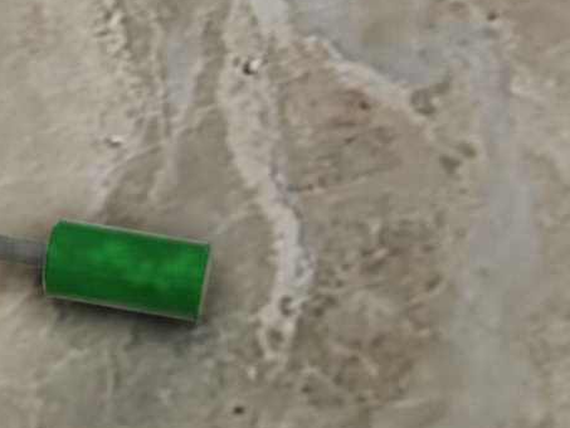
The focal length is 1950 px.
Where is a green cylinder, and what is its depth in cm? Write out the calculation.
Position in the image: (146, 281)
Opposite edges: (88, 303), (102, 224)
Size in pixels = sqrt((102 - 88)**2 + (303 - 224)**2) = 80 px
Real size ~ 1.5 cm
Distance from the camera = focal length * real size / size in pixels = 1950 * 1.5 / 80 = 36.6 cm
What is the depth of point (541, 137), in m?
0.391
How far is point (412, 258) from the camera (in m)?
0.378
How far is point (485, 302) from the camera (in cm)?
37.3
